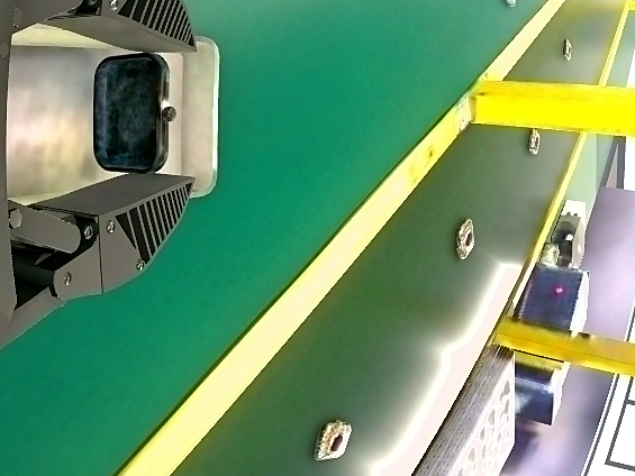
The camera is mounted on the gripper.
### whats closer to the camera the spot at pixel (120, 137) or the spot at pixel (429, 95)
the spot at pixel (120, 137)

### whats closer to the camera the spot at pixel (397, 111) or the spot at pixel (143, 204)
the spot at pixel (143, 204)

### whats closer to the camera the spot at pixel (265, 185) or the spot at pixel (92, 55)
the spot at pixel (92, 55)

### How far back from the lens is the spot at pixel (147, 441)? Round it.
roughly 0.28 m

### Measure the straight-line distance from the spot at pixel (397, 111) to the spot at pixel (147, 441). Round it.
roughly 0.34 m

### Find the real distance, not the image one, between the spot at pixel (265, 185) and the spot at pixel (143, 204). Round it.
roughly 0.18 m

